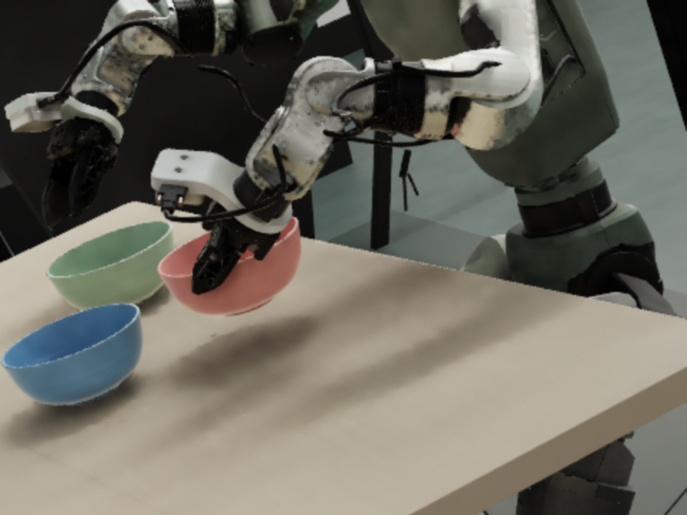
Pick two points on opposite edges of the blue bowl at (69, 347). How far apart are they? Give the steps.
Physical size ≈ 12.2 cm
Edges: (15, 384), (143, 333)
Size in the image = √((143 - 15)² + (384 - 333)²) = 138 px
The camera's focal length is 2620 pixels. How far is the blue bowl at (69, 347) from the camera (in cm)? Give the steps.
Distance = focal length · physical size / size in the image = 2620 · 12.2 / 138 = 231.6 cm
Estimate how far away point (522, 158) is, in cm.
244.3
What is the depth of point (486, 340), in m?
2.117
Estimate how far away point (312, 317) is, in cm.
234.2
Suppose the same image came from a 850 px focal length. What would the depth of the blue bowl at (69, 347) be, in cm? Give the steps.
Distance = focal length · physical size / size in the image = 850 · 12.2 / 138 = 75.1 cm
